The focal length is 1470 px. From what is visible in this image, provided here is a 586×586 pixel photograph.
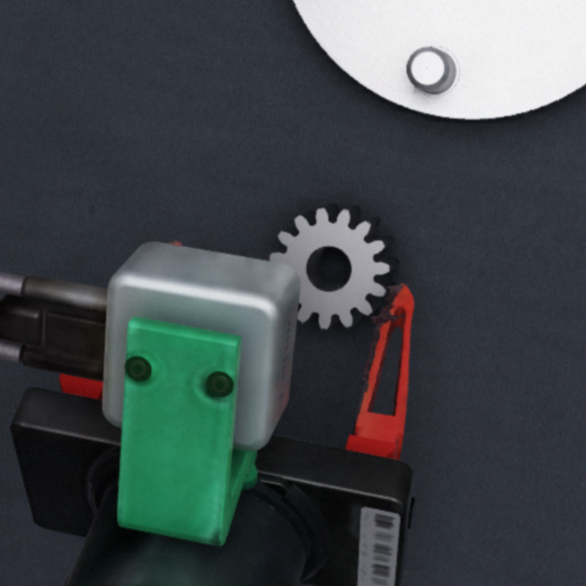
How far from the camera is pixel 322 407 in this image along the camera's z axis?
53.4 cm

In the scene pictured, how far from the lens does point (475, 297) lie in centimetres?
51.9

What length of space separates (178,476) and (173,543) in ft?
0.072

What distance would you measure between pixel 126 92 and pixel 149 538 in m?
0.217

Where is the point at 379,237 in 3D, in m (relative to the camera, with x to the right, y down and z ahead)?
(0.031, -0.020, 0.523)

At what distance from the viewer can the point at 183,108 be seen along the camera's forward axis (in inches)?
20.93

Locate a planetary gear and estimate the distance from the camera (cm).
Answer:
[357,241], 49.9 cm

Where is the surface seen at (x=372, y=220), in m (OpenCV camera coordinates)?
(0.028, -0.025, 0.507)

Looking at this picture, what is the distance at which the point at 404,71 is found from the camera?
50.7 cm

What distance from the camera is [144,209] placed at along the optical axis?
0.539 meters

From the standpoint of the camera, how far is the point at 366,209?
0.523 meters

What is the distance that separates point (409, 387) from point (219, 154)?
0.108 m

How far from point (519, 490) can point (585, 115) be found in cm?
13.6

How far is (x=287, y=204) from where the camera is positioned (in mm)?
528

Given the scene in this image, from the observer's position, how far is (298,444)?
0.388 m
